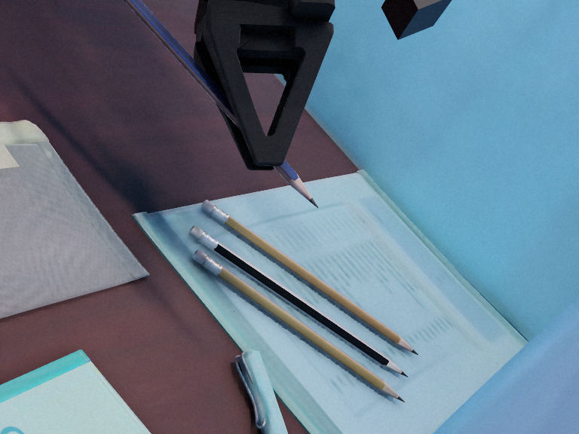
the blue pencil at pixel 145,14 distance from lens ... 555 mm
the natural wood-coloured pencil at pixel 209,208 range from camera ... 672 mm
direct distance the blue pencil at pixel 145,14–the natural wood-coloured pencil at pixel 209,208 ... 157 mm
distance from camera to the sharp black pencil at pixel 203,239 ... 642 mm
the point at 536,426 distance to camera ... 159 mm
